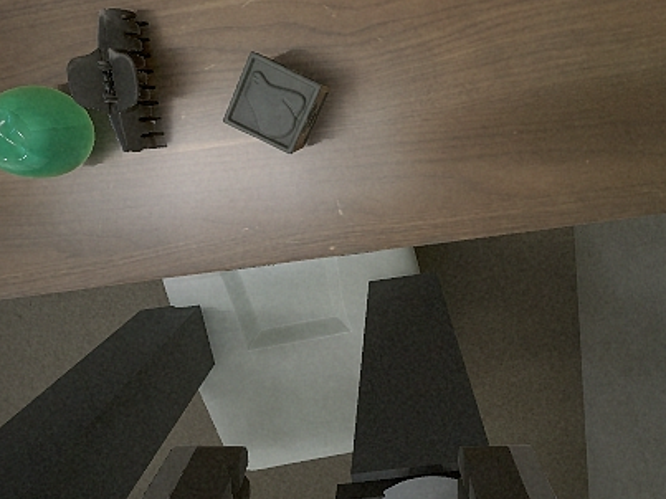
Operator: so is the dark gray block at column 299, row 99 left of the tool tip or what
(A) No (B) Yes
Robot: (B)
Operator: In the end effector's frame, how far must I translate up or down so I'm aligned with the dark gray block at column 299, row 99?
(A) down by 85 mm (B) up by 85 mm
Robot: (B)
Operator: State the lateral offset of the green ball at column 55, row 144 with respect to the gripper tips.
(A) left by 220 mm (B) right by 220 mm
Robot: (A)
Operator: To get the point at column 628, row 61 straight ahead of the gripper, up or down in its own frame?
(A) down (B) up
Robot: (B)
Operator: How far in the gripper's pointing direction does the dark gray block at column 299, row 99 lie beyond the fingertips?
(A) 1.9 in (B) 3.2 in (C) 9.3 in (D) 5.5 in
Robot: (C)
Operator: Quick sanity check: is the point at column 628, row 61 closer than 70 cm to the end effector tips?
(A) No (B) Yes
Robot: (B)
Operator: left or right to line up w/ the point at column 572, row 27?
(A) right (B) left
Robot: (A)
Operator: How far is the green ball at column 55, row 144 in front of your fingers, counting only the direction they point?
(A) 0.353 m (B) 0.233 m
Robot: (B)
